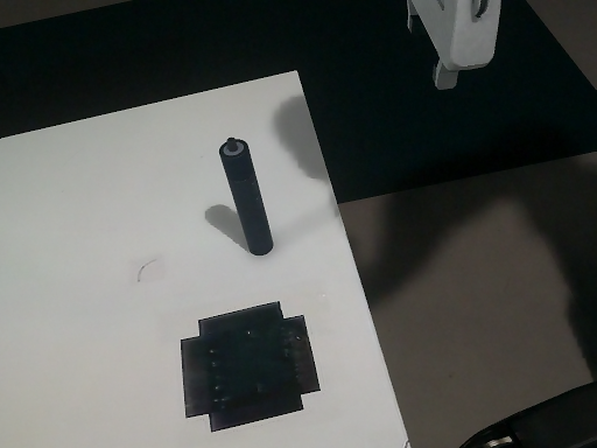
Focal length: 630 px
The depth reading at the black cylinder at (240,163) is 0.71 metres.
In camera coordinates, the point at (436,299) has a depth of 1.63 metres.
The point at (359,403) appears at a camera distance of 0.67 metres.
